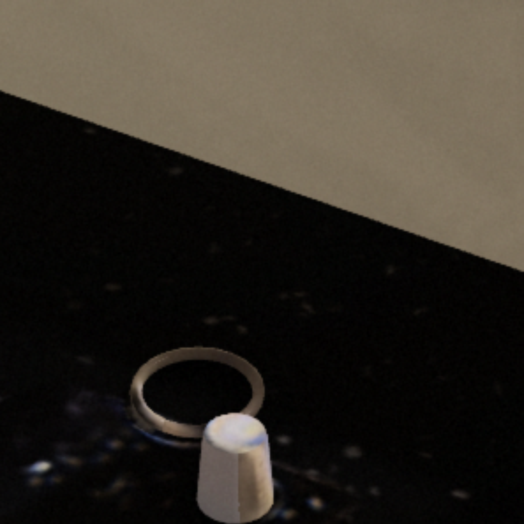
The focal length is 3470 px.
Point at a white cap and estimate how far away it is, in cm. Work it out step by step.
Location: (226, 489)
Endpoints: (199, 468), (271, 468)
Span in the image = 271 - 199 = 72 px
Physical span: about 1.4 cm
Depth = focal length * physical span / span in the image = 3470 * 1.4 / 72 = 67.5 cm
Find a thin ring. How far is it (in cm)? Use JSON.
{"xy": [212, 351], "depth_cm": 72.5}
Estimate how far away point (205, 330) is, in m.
0.736
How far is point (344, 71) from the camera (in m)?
0.739
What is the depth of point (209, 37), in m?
0.756
